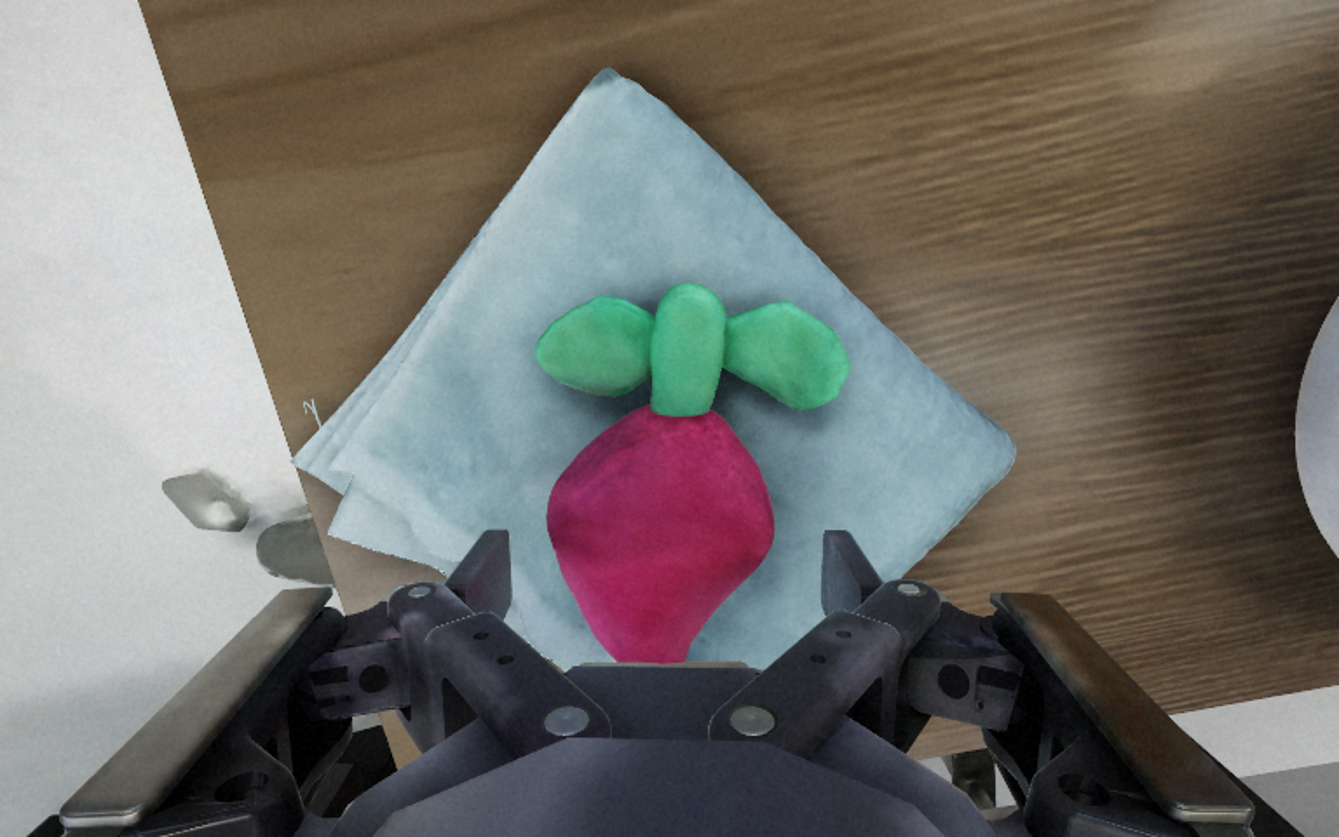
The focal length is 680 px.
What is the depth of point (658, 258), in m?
0.194
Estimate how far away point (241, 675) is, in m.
0.104
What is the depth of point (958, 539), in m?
0.244
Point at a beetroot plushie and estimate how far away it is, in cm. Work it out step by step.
Pixel: (625, 503)
Edges: (580, 610), (719, 298)
Size in the image = sqrt((719 - 580)^2 + (610 - 298)^2) = 342 px
Real size ≈ 9.3 cm
Depth = focal length * real size / size in the image = 680 * 9.3 / 342 = 18.5 cm
